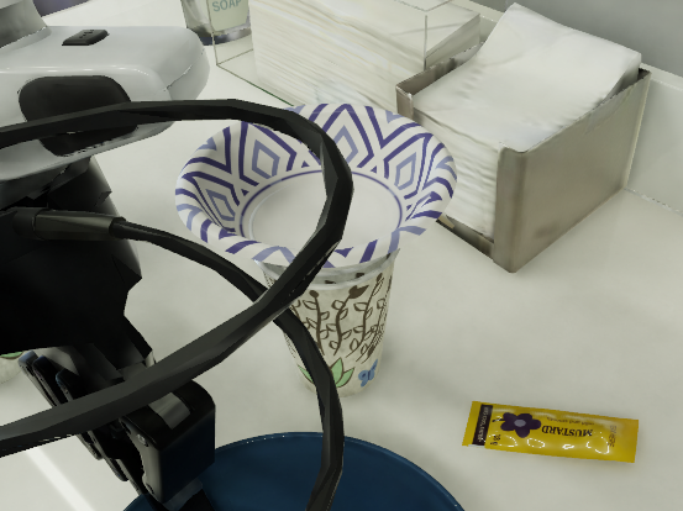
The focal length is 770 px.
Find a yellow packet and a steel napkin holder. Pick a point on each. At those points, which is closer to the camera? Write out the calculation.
Yellow packet: pixel (498, 421), depth ≈ 48.5 cm
Steel napkin holder: pixel (531, 222), depth ≈ 57.5 cm
Comparison: 48.5 < 57.5
Closer to the camera: yellow packet
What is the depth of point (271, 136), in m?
0.461
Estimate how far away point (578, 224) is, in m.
0.641
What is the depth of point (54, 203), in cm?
25.8
